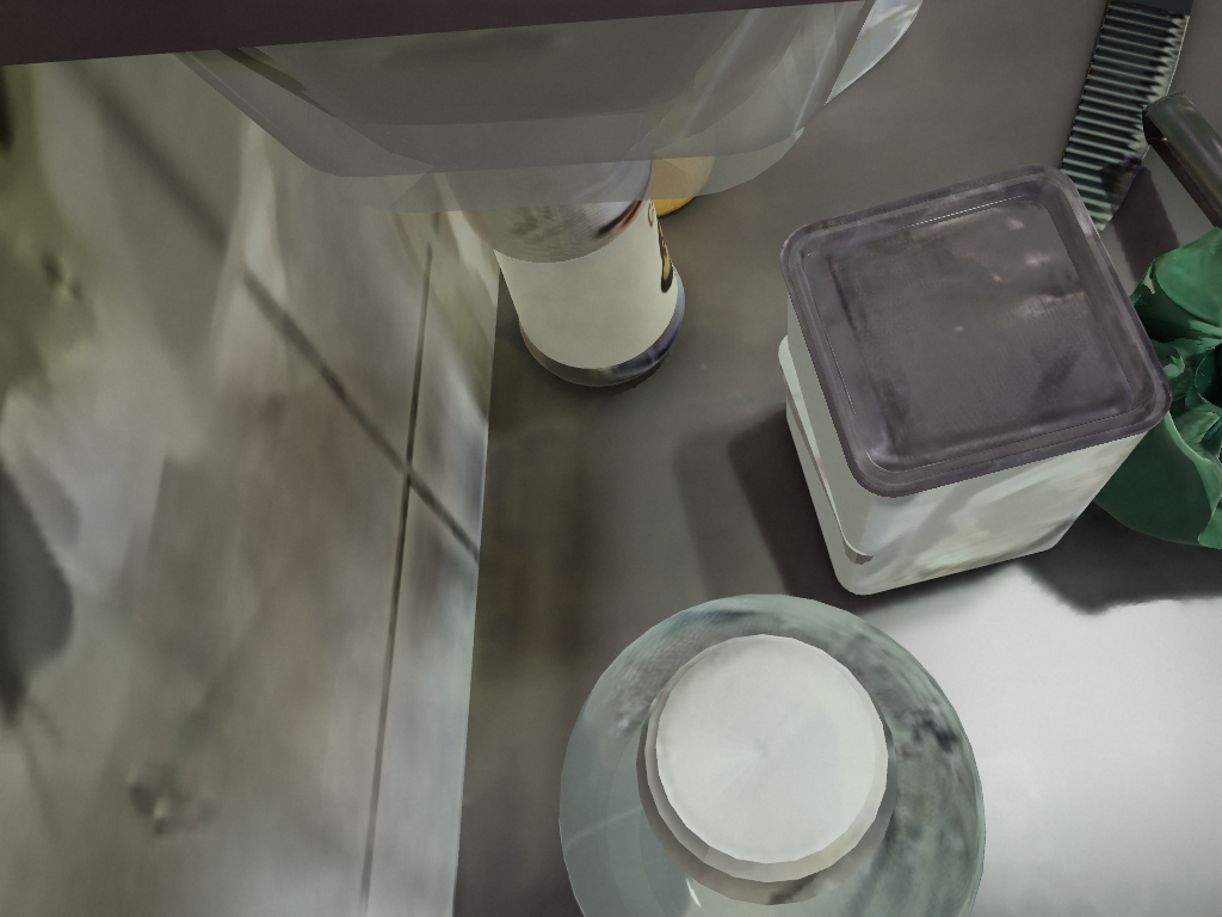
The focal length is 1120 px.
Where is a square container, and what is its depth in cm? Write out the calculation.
Position in the image: (1049, 343)
Endpoints: (816, 372), (1124, 287)
Size in the image = sqrt((1124 - 816)^2 + (372 - 287)^2) = 320 px
Actual size: about 10.5 cm
Distance from the camera = focal length * actual size / size in the image = 1120 * 10.5 / 320 = 36.8 cm
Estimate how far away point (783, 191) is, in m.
0.57
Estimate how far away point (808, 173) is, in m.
0.57
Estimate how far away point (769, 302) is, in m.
0.55
